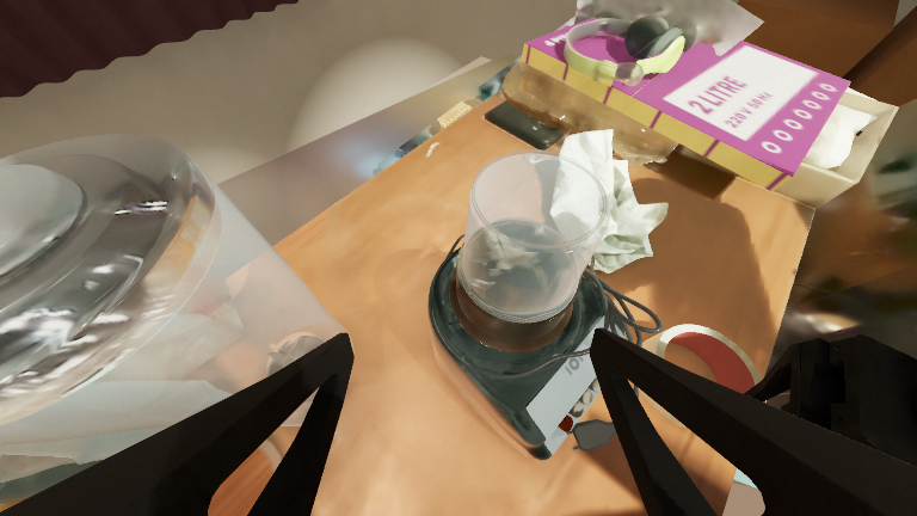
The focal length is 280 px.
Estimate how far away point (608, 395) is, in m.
0.098
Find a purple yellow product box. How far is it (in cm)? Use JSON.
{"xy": [752, 123], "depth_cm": 41.4}
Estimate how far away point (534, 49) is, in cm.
51.1
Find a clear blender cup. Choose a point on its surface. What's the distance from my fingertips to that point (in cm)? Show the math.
Where the fingertips would meet: pixel (471, 344), depth ≈ 11.1 cm
Clear blender cup: pixel (515, 206), depth ≈ 13.6 cm
Ahead = object depth − fingertip depth = 13.6 − 11.1 = 2.5 cm
Right of the fingertips ≈ 2.3 cm
Down from the fingertips ≈ -5.9 cm
Total distance = √(ahead² + right² + down²) = √(2.5² + 2.3² + (-5.9)²) = 6.8 cm
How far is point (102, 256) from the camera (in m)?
0.104
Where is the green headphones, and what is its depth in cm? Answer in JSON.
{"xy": [653, 43], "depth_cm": 46.2}
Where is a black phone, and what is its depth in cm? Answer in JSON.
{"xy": [519, 122], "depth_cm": 54.6}
